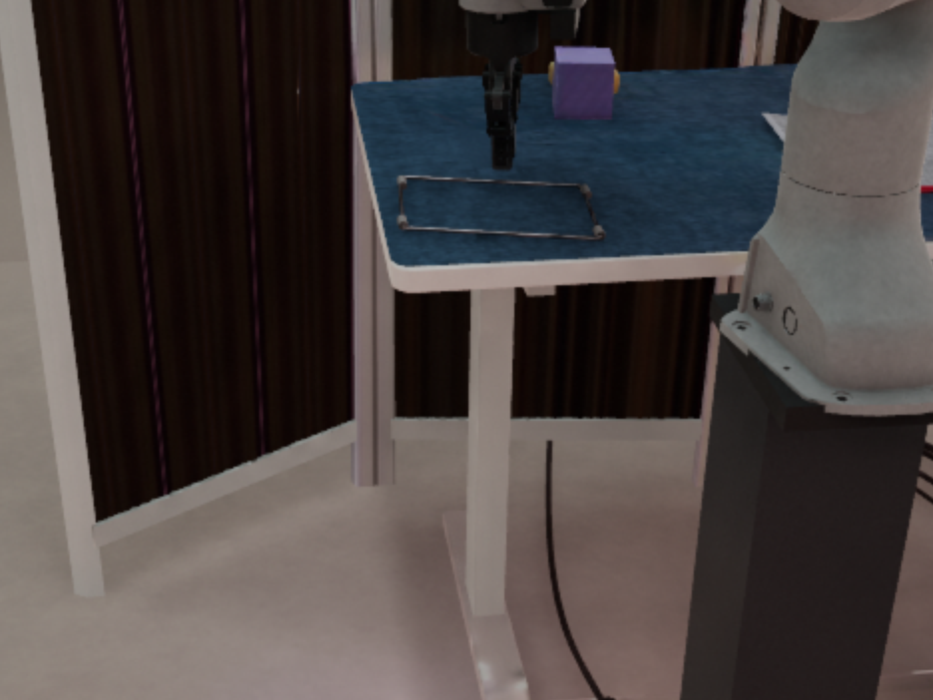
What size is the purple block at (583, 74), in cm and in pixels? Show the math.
Real size ≈ 9.1 cm
Edge pixels: (583, 48), (583, 119)
Size in pixels = 119 − 48 = 71 px
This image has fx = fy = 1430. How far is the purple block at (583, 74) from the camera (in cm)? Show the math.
Depth = focal length × real size ÷ size in pixels = 1430 × 9.1 ÷ 71 = 183.3 cm
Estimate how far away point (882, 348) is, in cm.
109.7
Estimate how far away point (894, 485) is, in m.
1.23
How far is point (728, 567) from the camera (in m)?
1.31
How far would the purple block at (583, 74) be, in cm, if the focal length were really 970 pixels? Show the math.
Depth = focal length × real size ÷ size in pixels = 970 × 9.1 ÷ 71 = 124.3 cm
